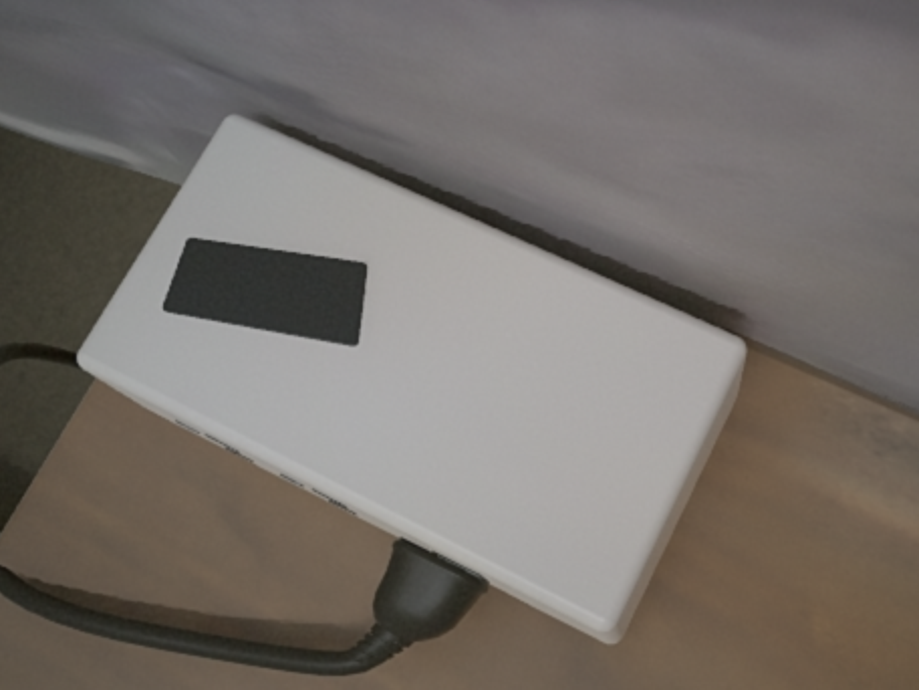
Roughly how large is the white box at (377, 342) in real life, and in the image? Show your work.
Actual span ≈ 14.0 cm
Endpoints: (153, 230), (688, 498)
Span in pixels = sqrt((688 - 153)^2 + (498 - 230)^2) = 598 px
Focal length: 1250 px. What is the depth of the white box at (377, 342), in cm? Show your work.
Distance from the camera = focal length * actual span / span in pixels = 1250 * 14.0 / 598 = 29.3 cm
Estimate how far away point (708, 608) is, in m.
0.306
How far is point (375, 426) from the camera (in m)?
0.278
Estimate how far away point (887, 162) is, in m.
0.196
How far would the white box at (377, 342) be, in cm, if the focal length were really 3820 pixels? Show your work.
Distance from the camera = focal length * actual span / span in pixels = 3820 * 14.0 / 598 = 89.4 cm
